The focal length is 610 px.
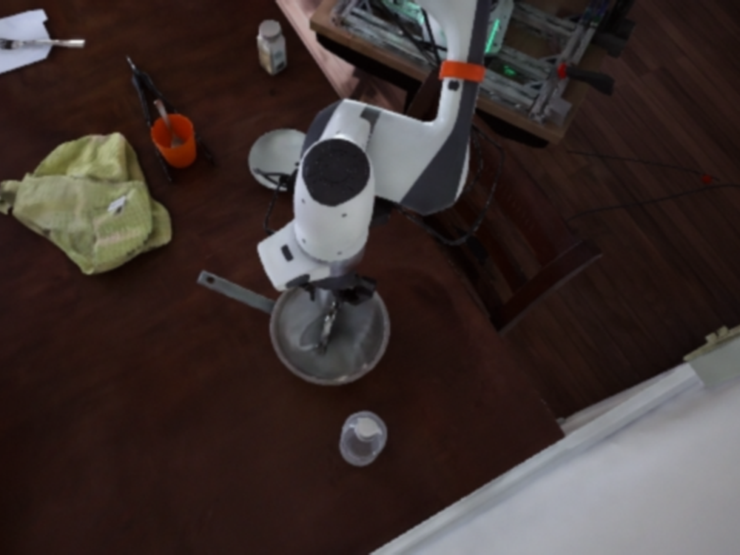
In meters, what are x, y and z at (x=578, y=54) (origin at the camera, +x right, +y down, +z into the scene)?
(0.431, -0.461, 1.296)

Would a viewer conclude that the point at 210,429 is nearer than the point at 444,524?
No

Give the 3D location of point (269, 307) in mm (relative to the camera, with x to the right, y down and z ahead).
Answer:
(-166, 50, 1005)

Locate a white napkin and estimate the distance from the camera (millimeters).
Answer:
[30, 20], 1290 millimeters

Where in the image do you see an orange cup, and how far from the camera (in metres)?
(162,136), 1.158 metres

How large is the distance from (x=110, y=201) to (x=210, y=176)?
192mm

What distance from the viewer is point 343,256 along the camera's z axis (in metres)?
0.709

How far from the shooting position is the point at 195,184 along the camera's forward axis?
3.854 feet

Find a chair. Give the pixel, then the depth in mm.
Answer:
(535, 222), 1023 mm

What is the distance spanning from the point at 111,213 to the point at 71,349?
24.7 cm

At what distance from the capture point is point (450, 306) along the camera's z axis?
1.117 m

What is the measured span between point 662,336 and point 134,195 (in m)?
1.618

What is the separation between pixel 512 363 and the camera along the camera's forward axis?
1.084 m

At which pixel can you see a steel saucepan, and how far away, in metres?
(221, 284), 0.992 metres

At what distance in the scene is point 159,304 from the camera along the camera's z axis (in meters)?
1.078

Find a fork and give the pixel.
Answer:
(80, 42)

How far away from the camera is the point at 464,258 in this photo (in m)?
1.207

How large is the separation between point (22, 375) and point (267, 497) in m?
0.464

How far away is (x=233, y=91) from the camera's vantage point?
4.146 feet

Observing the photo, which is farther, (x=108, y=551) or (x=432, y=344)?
(x=432, y=344)

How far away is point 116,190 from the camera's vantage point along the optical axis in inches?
43.58

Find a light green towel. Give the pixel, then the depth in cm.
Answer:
[87,201], 108.9 cm

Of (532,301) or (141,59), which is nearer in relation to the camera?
(532,301)
